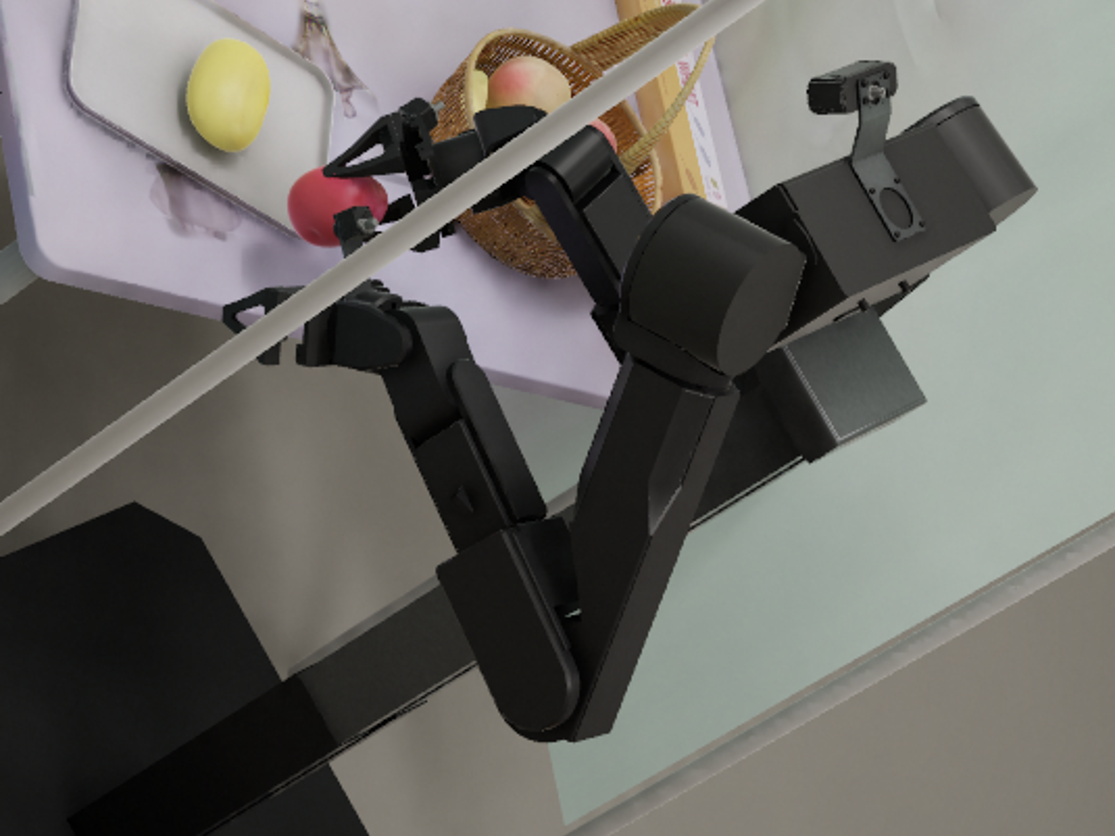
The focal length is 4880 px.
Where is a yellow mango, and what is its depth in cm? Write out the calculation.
Pixel: (217, 71)
Edge pixels: (188, 81), (266, 107)
Size in the image = sqrt((266 - 188)**2 + (107 - 81)**2) = 82 px
True size ~ 7.6 cm
Depth = focal length * true size / size in the image = 4880 * 7.6 / 82 = 452.3 cm
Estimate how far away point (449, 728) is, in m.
5.567
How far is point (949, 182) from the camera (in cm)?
422.9
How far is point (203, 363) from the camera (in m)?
4.045
